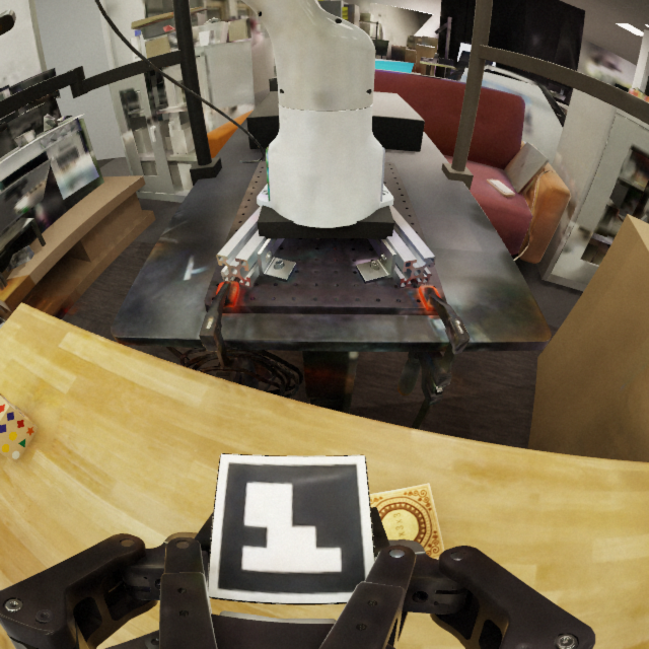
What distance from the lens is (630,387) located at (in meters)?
0.512

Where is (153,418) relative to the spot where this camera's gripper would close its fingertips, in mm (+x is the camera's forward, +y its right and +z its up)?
(180, -169, -10)

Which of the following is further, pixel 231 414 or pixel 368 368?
pixel 368 368

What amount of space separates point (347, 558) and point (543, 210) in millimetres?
1555

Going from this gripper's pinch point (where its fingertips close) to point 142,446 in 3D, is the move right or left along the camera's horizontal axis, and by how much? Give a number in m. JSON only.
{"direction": "left", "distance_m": 0.174}

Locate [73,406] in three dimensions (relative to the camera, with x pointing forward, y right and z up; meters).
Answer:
(0.312, -0.301, -0.098)

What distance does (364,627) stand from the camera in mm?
50

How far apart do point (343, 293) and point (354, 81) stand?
24.7 cm

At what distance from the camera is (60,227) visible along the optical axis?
4.495 ft

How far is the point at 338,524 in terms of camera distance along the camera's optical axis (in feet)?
0.323

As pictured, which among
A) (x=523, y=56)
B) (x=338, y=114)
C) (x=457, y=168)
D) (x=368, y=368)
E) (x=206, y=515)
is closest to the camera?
(x=206, y=515)

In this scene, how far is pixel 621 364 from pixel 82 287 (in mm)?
2270

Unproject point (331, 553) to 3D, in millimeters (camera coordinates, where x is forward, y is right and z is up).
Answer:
(91, 2, -75)

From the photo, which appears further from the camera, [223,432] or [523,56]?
[523,56]

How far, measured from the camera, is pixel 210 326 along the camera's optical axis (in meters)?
0.331

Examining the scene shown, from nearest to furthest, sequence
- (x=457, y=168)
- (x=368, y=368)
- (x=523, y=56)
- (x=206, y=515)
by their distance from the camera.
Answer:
(x=206, y=515) → (x=523, y=56) → (x=457, y=168) → (x=368, y=368)

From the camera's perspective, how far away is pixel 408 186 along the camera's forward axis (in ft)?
2.068

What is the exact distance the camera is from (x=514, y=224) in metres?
1.278

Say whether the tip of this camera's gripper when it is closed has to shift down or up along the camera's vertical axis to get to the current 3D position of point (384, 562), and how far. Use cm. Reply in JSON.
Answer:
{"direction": "up", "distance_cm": 1.9}

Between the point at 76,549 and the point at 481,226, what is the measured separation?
73.8 centimetres

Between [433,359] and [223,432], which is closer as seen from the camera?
[223,432]

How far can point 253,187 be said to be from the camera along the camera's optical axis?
1.961 ft

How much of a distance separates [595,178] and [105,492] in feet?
5.974

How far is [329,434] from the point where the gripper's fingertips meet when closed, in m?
0.176

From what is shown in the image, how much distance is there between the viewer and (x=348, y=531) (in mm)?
97

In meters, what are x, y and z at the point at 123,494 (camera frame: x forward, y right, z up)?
(0.254, -0.197, -0.166)

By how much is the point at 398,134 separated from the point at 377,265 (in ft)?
1.675
